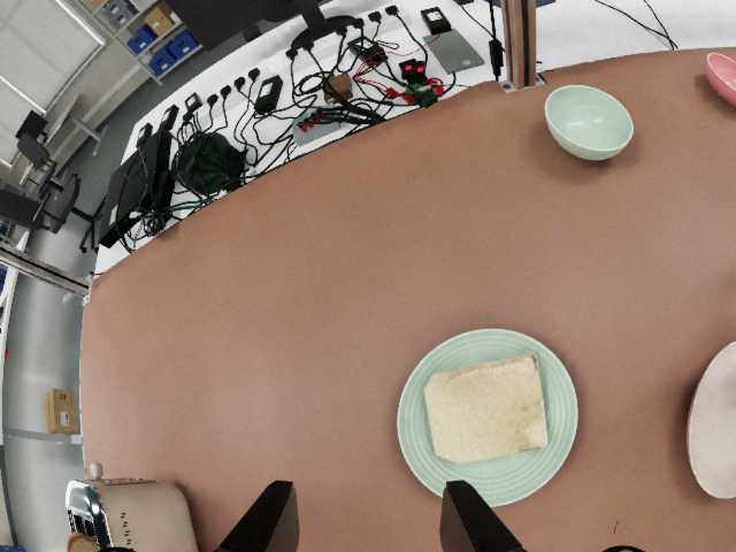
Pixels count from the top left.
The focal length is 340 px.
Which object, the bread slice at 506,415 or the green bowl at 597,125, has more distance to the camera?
the green bowl
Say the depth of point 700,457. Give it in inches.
approx. 8.6in
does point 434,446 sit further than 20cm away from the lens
yes
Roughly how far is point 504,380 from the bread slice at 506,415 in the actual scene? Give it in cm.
approx. 3.9cm
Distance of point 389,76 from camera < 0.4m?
no
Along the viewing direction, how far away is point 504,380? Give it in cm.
approx. 32.8cm
